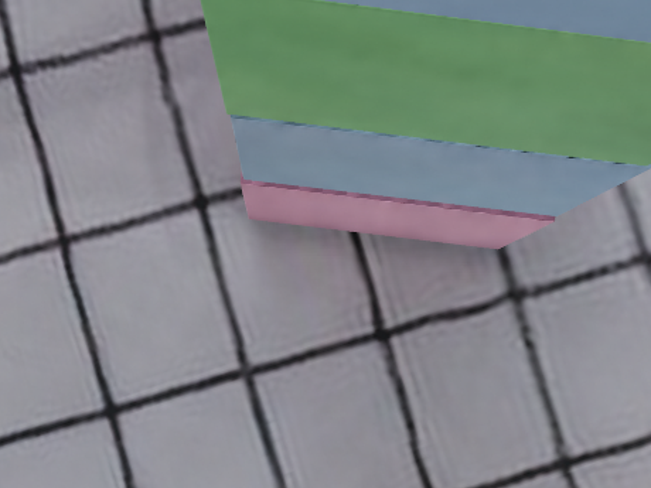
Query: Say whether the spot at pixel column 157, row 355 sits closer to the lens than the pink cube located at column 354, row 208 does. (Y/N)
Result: N
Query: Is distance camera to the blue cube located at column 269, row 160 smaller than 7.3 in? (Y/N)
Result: N
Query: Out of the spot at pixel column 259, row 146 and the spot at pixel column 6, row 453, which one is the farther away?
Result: the spot at pixel column 6, row 453
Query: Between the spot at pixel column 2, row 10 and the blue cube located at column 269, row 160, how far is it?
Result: approximately 5.5 in
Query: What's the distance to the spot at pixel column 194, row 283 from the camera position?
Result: approximately 13.4 in
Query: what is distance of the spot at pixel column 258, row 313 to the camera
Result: approximately 13.4 in
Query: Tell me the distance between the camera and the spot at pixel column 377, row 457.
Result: approximately 13.3 in
